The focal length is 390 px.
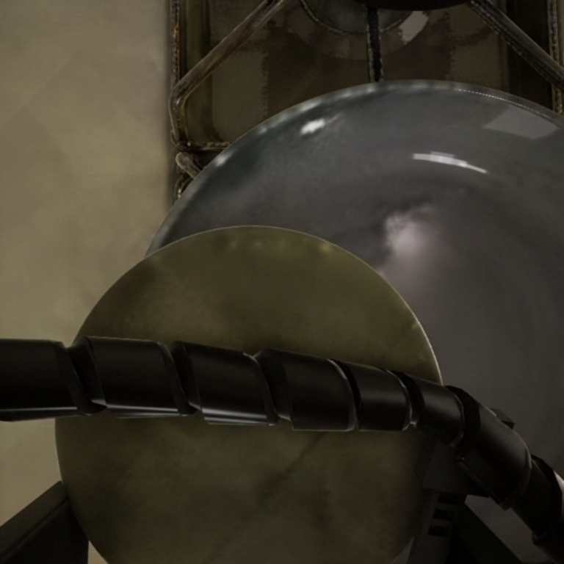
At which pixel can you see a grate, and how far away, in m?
(183,86), 0.187 m

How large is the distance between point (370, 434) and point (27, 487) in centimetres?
21.9

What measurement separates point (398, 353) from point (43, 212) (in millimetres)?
216

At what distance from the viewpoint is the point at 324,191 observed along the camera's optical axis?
174 millimetres

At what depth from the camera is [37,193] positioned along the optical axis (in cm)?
22.2

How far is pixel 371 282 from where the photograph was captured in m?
0.088

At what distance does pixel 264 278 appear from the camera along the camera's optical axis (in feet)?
0.285

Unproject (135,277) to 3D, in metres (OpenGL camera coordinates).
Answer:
(-0.033, 0.001, -0.088)

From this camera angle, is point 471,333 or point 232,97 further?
point 232,97

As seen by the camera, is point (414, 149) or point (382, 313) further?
point (414, 149)

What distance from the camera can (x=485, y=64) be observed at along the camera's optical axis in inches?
9.65

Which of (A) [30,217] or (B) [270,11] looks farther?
(A) [30,217]

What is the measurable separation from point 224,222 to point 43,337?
135 mm

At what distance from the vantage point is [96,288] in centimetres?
21.9

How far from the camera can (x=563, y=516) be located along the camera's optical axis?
0.206 feet

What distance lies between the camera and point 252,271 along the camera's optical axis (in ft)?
0.286

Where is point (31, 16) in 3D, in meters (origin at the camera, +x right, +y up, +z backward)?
(-0.144, 0.153, -0.227)

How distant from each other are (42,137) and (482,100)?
224 mm
